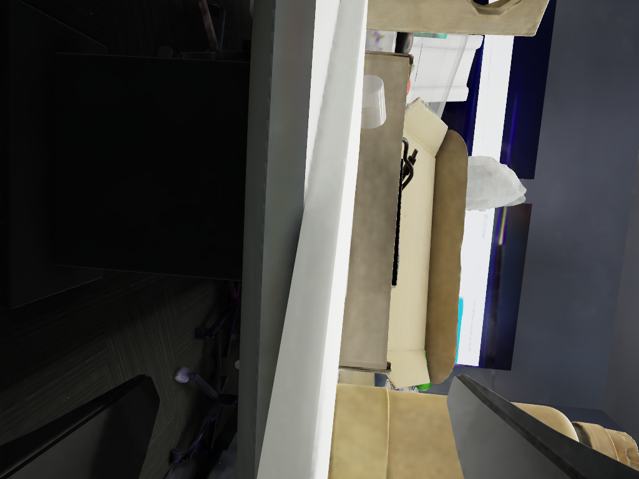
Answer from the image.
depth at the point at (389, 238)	39 cm
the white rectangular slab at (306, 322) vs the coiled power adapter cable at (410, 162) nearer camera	the white rectangular slab
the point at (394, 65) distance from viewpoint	41 cm
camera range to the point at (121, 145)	119 cm
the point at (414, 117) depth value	55 cm
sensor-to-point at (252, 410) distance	14 cm
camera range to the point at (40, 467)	7 cm
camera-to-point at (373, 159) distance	40 cm
